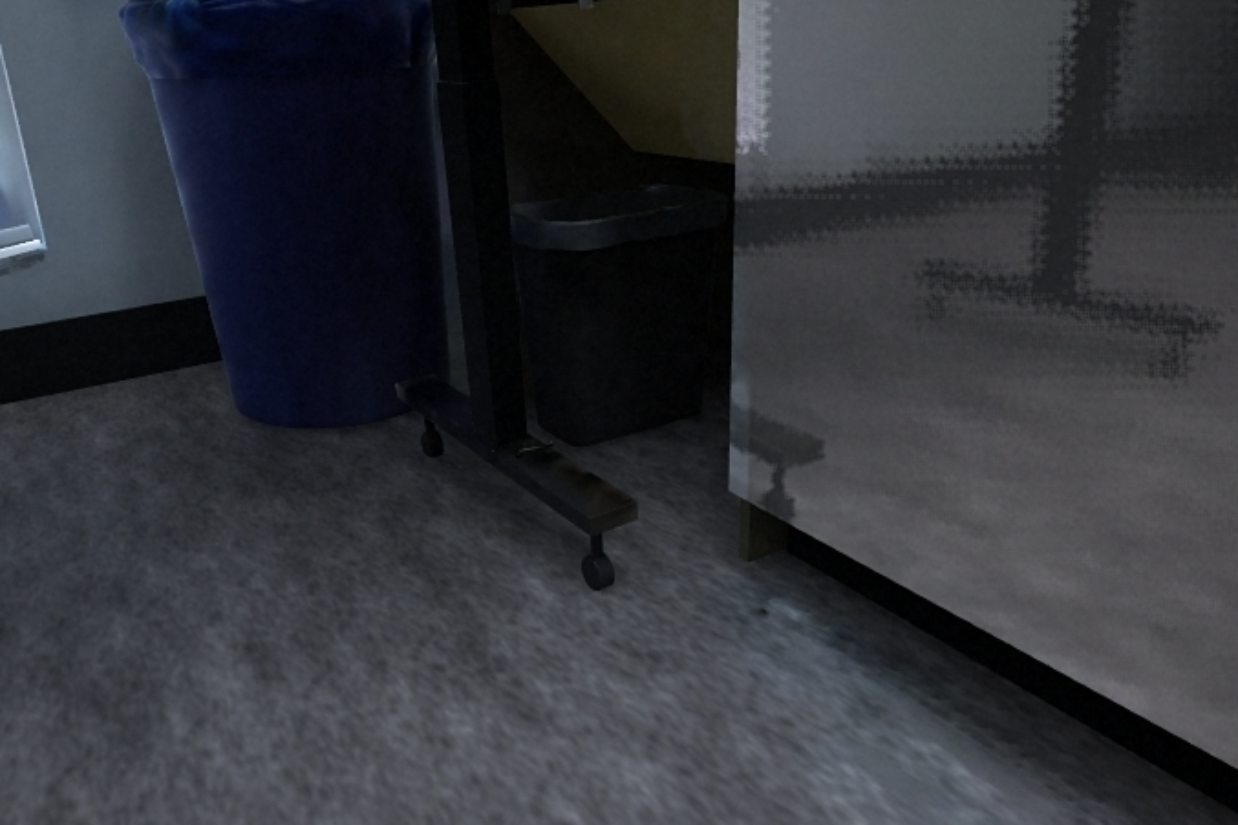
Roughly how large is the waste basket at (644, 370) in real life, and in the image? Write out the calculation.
Physical size ~ 42.7 cm
Edges: (614, 188), (648, 429)
Size in pixels = sqrt((648 - 614)**2 + (429 - 188)**2) = 243 px
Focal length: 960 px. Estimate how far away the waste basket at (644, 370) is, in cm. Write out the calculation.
Distance from the camera = focal length * physical size / size in pixels = 960 * 42.7 / 243 = 168.7 cm
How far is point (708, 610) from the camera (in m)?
1.17
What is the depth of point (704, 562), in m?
1.27
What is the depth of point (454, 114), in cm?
116.4
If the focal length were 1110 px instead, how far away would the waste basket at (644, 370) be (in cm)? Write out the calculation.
Distance from the camera = focal length * physical size / size in pixels = 1110 * 42.7 / 243 = 195.0 cm
